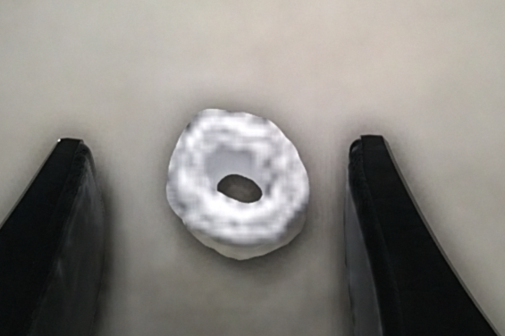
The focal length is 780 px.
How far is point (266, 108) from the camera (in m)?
0.13
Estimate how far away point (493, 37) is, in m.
0.14
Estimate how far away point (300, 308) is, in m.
0.12
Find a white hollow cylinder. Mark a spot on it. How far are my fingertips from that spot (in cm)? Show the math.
Where the fingertips would meet: pixel (223, 178), depth ≈ 12.6 cm
White hollow cylinder: pixel (261, 145), depth ≈ 10.8 cm
Ahead = object depth - fingertip depth = 10.8 - 12.6 = -1.8 cm
Right of the fingertips ≈ 0.6 cm
Down from the fingertips ≈ -0.7 cm
Total distance = sqrt(ahead^2 + right^2 + down^2) = sqrt((-1.8)^2 + 0.6^2 + (-0.7)^2) = 2.0 cm
